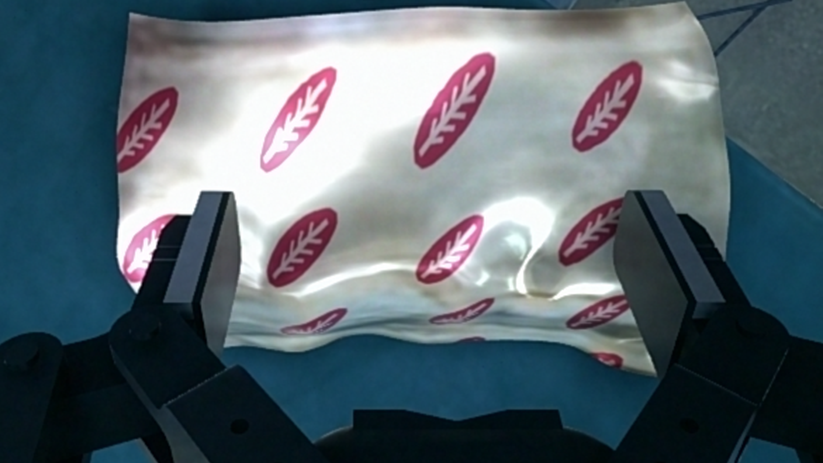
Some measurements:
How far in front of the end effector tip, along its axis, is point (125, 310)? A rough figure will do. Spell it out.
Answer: two centimetres
